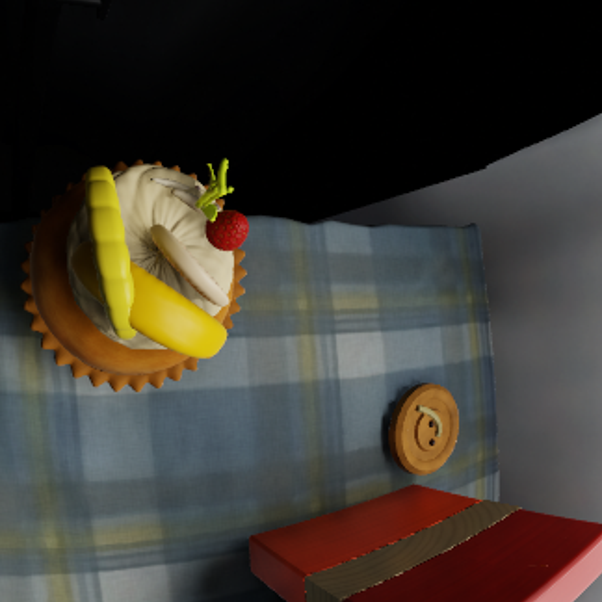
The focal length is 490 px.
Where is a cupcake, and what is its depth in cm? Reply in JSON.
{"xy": [103, 290], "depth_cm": 10.6}
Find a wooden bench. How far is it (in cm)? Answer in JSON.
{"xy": [411, 556], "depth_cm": 14.0}
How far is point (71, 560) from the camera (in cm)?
14.9
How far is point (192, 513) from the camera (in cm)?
17.1
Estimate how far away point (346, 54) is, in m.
0.51
